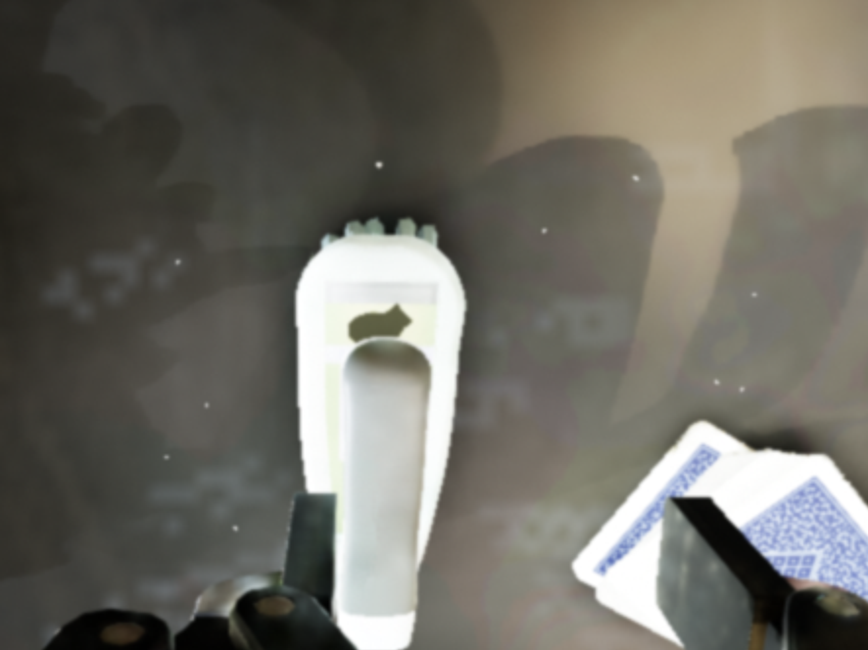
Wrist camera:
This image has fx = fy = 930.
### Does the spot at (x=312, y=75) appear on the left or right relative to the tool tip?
left

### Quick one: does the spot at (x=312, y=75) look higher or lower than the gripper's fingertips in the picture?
higher

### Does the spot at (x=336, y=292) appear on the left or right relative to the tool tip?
left

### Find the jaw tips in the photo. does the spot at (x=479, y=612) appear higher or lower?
lower

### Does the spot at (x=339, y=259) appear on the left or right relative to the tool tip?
left

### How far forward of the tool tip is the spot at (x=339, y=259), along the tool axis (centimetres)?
approximately 6.3 cm

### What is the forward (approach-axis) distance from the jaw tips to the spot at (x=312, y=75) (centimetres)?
approximately 8.6 cm

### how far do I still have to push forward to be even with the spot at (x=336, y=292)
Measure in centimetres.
approximately 6.5 cm

